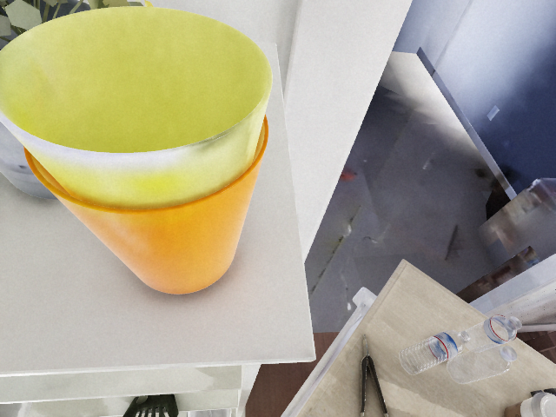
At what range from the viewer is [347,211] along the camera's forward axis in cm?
228.9

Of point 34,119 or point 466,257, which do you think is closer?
point 34,119

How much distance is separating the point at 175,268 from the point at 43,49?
0.086m

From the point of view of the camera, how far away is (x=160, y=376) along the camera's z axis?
1.204 feet

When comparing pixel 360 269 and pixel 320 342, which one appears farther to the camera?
pixel 360 269

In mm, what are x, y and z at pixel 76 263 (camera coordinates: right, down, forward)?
(-106, 29, 166)

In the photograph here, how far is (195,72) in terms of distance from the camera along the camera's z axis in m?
0.128

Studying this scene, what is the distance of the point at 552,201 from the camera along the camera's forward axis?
5.834 feet

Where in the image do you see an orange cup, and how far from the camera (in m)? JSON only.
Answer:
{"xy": [166, 236], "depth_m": 0.100}

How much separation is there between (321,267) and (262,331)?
6.165 ft

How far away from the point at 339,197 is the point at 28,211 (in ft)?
7.421

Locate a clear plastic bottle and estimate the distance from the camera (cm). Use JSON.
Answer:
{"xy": [418, 363], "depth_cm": 76.9}

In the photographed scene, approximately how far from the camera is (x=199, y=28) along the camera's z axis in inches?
4.58

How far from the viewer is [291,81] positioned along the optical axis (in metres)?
0.397

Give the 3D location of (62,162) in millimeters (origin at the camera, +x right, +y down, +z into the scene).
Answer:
(-50, -11, 73)

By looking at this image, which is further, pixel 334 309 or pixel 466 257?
pixel 466 257

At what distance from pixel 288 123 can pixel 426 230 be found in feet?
6.973

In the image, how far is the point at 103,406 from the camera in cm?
54.4

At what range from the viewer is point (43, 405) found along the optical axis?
0.535m
